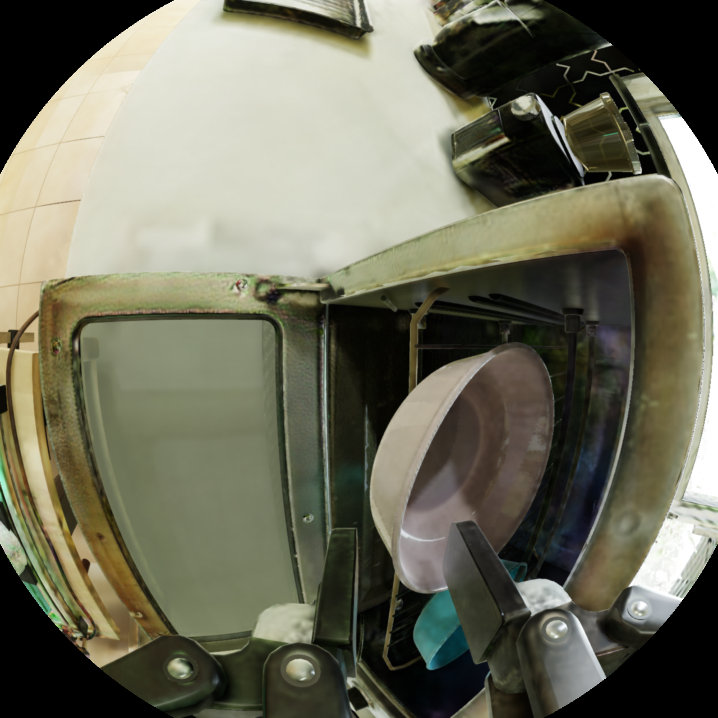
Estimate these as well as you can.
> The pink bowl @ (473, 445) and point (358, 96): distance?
About 42 centimetres.
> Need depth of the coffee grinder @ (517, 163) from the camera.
About 27 centimetres.
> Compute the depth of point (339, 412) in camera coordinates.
About 19 centimetres.
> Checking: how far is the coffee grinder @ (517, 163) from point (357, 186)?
About 23 centimetres.
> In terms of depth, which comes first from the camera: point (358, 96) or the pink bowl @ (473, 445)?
The pink bowl @ (473, 445).
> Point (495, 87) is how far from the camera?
About 31 centimetres.
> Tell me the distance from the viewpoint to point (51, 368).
About 9 centimetres.
